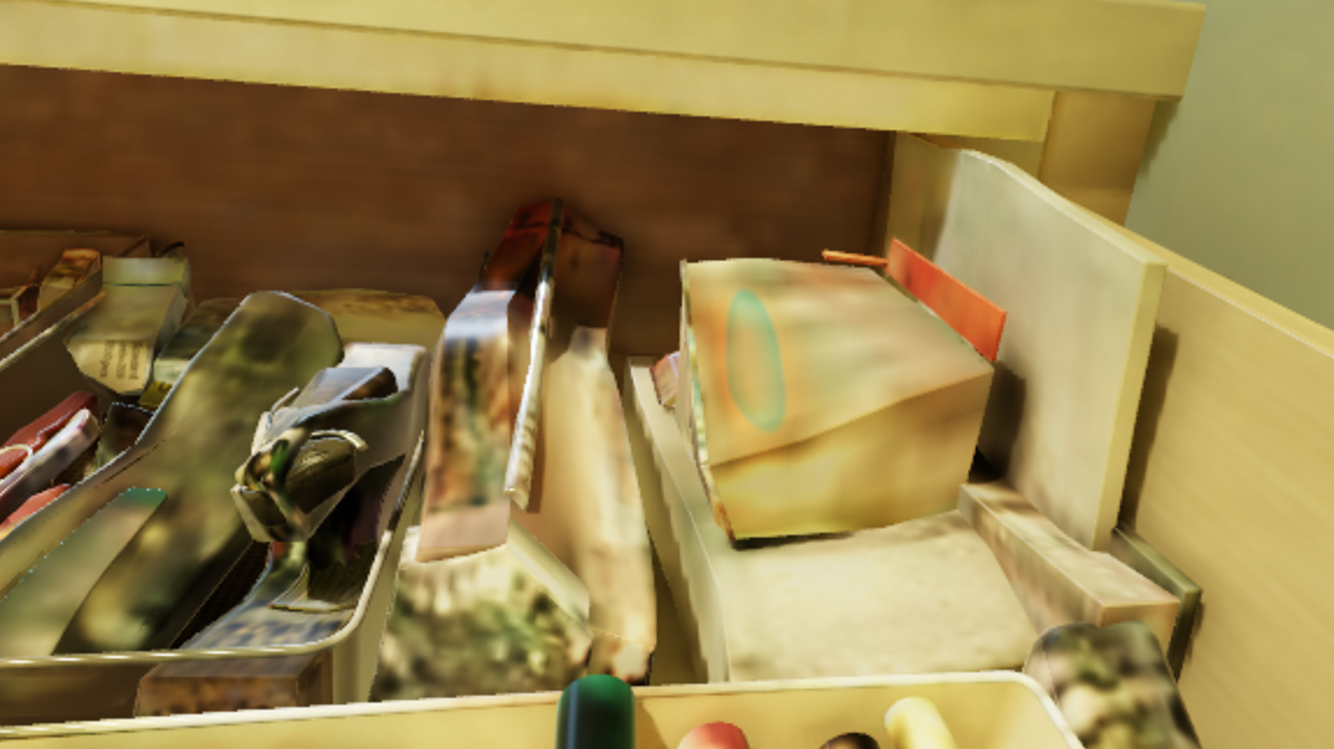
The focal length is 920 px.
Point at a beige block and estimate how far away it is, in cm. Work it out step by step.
Location: (806, 359)
Edges: (675, 402), (993, 375)
Size in pixels = sqrt((993 - 675)**2 + (402 - 375)**2) = 319 px
Real size ~ 11.0 cm
Distance = focal length * real size / size in pixels = 920 * 11.0 / 319 = 31.7 cm
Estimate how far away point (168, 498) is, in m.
0.27
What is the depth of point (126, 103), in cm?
41.6
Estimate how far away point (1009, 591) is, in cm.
26.5
